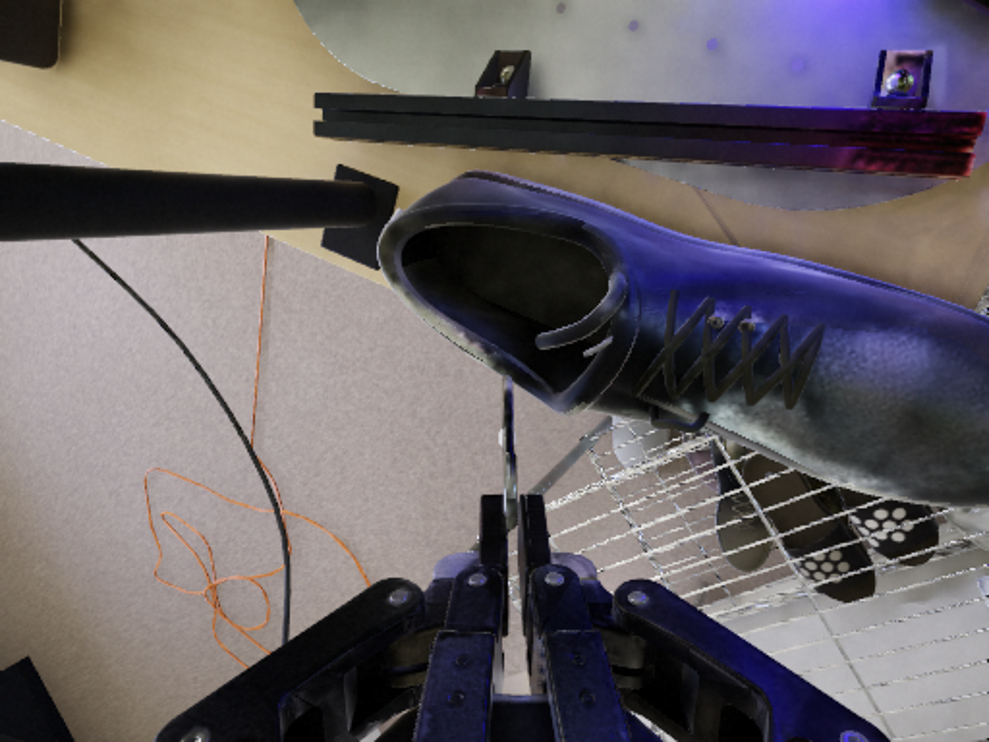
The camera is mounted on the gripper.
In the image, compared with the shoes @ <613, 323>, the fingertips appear lower.
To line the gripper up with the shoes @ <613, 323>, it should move 4.3 cm to the right and 4.2 cm up.
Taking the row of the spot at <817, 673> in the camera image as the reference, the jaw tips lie above it.
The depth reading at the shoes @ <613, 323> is 26.0 cm.
